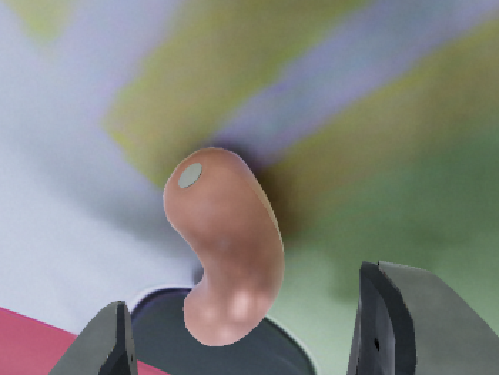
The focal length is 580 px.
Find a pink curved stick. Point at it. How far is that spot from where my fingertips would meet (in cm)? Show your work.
Where the fingertips would meet: pixel (238, 313), depth ≈ 12.8 cm
Pink curved stick: pixel (224, 198), depth ≈ 10.5 cm
Forward = object depth - fingertip depth = 10.5 - 12.8 = -2.3 cm
Right of the fingertips ≈ -0.2 cm
Down from the fingertips ≈ -2.4 cm
Straight-line distance = √(forward² + right² + down²) = √((-2.3)² + (-0.2)² + (-2.4)²) = 3.3 cm
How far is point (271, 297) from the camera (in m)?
0.133
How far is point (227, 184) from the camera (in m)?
0.105
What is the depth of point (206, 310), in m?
0.142
